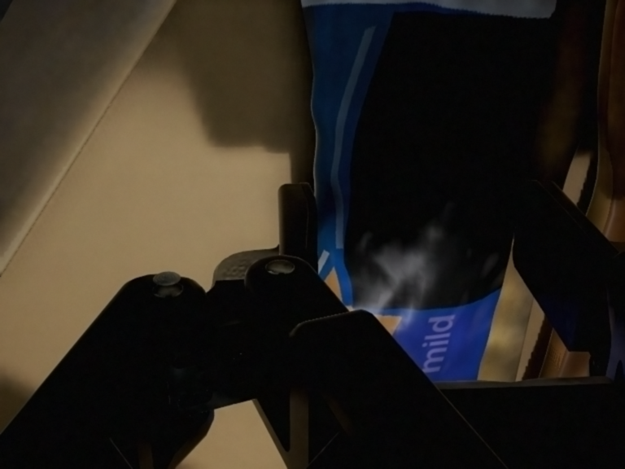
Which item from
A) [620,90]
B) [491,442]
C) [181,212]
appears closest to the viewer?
[491,442]

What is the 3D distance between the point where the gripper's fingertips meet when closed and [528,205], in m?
0.026

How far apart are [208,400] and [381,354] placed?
0.040 m

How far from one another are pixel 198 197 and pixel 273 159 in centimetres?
2.1

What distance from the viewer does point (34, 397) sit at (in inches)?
3.66

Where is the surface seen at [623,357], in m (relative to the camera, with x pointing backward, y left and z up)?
(-0.102, -0.043, -0.017)

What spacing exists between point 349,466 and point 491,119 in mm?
94

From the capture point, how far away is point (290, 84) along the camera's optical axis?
0.174 metres

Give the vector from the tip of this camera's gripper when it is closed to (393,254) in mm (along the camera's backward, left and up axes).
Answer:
(0, 4, -9)

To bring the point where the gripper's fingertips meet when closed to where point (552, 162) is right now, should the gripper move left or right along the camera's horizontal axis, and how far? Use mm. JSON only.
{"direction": "right", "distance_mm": 33}

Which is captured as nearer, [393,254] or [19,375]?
[393,254]

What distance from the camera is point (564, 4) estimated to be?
158 millimetres

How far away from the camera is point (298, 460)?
0.362ft

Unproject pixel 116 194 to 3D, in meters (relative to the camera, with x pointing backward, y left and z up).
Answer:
(-0.185, 0.049, 0.010)

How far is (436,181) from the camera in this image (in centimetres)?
16.3

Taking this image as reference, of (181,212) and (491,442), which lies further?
(181,212)

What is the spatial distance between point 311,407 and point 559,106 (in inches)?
3.98

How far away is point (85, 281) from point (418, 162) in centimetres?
9.4

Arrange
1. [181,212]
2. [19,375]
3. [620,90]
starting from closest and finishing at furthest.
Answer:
[620,90] < [181,212] < [19,375]

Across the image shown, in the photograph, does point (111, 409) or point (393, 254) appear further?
point (393, 254)

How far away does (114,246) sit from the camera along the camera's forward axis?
19.1cm

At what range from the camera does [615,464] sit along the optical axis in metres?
0.087

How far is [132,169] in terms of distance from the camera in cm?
18.2

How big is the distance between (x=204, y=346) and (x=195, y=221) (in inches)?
3.03

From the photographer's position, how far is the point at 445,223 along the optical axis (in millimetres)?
168

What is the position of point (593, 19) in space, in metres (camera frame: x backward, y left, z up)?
(-0.160, -0.061, 0.046)

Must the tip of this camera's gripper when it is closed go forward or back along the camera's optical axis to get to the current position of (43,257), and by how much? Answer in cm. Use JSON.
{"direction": "forward", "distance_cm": 2.0}
